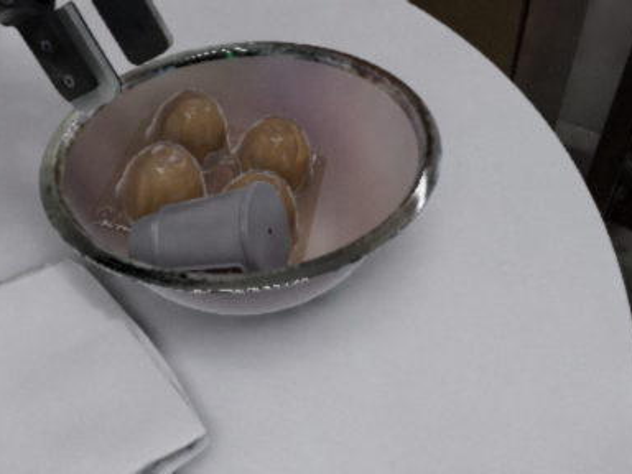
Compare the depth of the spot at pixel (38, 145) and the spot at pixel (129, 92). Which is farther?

the spot at pixel (38, 145)

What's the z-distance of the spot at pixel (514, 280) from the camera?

413 millimetres

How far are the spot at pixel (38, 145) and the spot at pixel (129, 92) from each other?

109 millimetres

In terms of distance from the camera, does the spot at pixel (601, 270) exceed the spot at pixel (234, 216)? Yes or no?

yes

